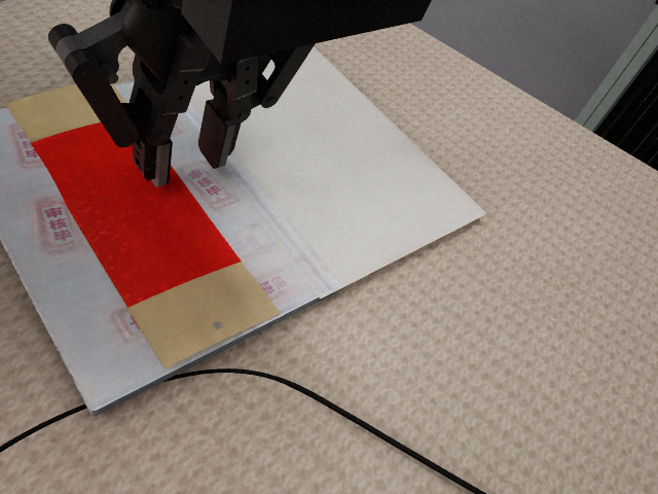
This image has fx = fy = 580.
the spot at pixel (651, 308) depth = 0.399 m.
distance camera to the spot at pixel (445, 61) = 0.543 m.
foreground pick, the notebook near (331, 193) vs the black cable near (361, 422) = The black cable.
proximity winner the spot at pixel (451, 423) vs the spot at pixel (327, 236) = The spot at pixel (451, 423).
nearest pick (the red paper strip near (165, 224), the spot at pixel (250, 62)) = The spot at pixel (250, 62).
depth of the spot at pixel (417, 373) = 0.321 m.
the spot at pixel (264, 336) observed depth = 0.312 m.
